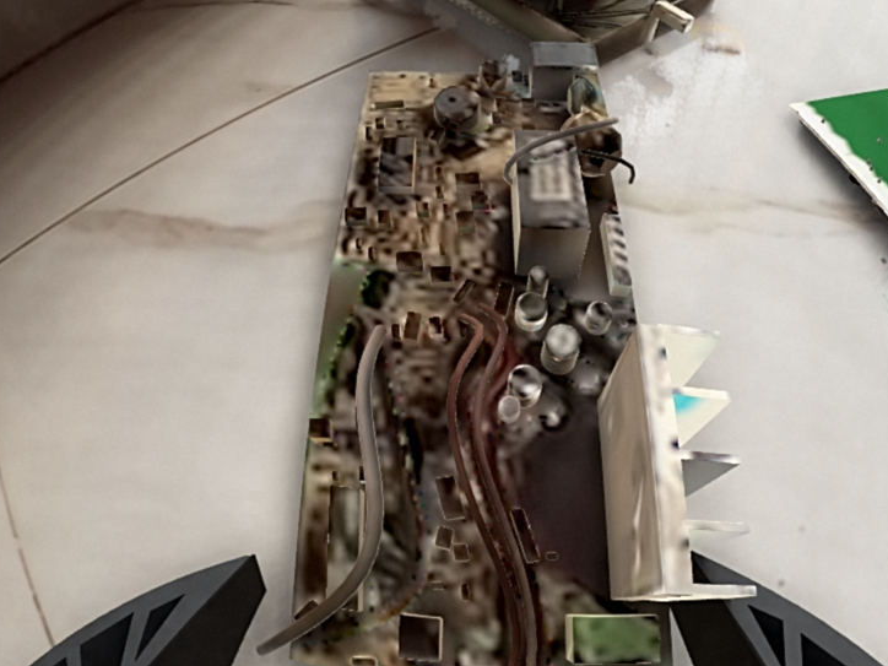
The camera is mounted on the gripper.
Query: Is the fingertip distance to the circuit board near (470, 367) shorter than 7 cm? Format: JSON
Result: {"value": true}
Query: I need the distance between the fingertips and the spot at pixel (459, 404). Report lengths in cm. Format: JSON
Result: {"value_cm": 4.0}
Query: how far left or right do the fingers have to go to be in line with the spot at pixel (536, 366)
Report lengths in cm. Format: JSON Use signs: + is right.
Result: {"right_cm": 1.5}
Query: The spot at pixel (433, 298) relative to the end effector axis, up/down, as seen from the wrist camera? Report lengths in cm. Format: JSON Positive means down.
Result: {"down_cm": -3.6}
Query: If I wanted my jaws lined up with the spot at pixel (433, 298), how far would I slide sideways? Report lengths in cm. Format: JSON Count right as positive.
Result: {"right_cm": -0.8}
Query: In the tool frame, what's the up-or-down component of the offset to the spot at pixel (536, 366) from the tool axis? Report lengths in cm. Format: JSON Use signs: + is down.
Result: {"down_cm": -2.4}
